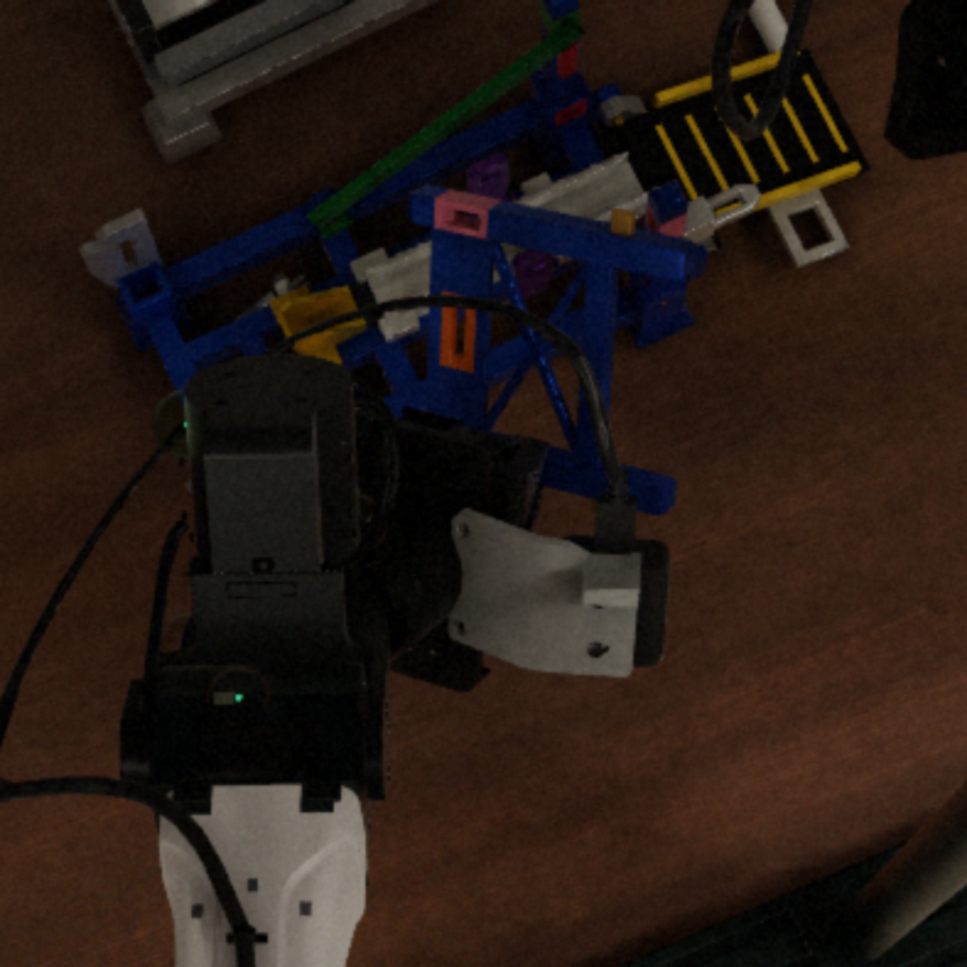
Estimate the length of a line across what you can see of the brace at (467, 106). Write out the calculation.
Physical span ≈ 14.3 cm
Opposite edges: (313, 223), (578, 24)
Span in pixels = √((578 − 313)² + (223 − 24)²) = 331 px
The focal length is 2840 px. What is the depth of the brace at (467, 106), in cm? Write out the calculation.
Distance from the camera = focal length × physical span / span in pixels = 2840 × 14.3 / 331 = 122.7 cm
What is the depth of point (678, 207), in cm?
112.1
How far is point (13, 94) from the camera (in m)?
1.307
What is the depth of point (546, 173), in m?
1.234
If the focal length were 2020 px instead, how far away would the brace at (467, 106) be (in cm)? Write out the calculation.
Distance from the camera = focal length × physical span / span in pixels = 2020 × 14.3 / 331 = 87.3 cm
